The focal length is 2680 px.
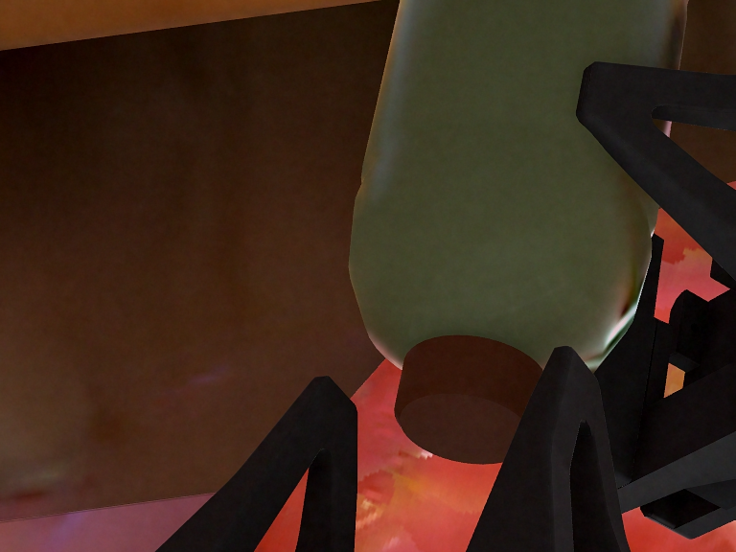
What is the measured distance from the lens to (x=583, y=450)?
52.2cm

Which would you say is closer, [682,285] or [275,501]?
[275,501]

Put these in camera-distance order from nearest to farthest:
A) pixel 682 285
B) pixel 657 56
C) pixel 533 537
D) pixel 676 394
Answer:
1. pixel 533 537
2. pixel 657 56
3. pixel 676 394
4. pixel 682 285

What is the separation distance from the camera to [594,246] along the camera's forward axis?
0.540m

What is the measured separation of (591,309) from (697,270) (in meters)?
0.234

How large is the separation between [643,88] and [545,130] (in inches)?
0.97

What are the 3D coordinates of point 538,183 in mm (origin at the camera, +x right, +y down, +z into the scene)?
(34, -19, 538)

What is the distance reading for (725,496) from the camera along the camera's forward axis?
2.010ft

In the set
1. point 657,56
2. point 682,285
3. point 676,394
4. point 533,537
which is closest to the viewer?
point 533,537

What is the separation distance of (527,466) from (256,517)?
0.062 metres

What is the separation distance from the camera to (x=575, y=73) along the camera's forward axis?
0.554 meters

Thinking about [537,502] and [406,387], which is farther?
[406,387]

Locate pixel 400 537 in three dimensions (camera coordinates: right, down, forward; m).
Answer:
(0.009, 0.076, 0.783)

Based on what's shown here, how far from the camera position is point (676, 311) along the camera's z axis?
66.0 cm

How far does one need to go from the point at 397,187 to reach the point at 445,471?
25.6cm

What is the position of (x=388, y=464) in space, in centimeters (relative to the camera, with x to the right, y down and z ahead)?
(0.6, 5.5, 77.9)

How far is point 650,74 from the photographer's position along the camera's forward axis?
55.8 centimetres

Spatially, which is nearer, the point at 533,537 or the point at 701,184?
the point at 533,537

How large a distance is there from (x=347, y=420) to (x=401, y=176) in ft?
0.172

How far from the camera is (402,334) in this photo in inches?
21.55

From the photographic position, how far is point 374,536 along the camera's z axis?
779 millimetres

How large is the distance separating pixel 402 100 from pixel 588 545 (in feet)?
0.347

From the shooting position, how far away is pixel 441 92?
55.4cm
